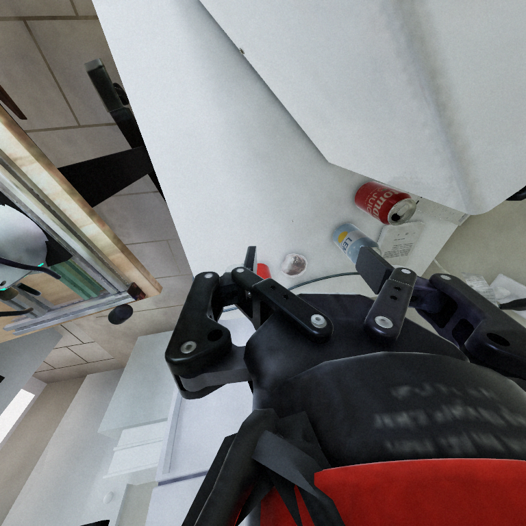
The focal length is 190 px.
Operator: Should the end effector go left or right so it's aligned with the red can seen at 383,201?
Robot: The answer is right.
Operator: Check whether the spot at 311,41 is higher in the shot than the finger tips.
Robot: Yep.
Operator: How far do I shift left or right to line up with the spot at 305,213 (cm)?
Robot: Around 6 centimetres to the right.
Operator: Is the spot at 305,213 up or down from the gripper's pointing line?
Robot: Move down.
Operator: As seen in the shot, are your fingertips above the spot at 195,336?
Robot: Yep.
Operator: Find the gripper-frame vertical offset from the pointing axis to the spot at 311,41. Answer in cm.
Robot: It's 15 centimetres up in the gripper's frame.
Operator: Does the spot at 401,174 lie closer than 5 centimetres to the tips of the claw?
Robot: nope
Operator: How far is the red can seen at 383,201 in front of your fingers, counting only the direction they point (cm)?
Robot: Estimated 23 centimetres.
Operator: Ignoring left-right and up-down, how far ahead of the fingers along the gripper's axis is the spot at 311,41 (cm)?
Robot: Around 5 centimetres forward.
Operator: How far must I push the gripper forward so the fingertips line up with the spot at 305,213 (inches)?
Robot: 12 inches from the fingertips.
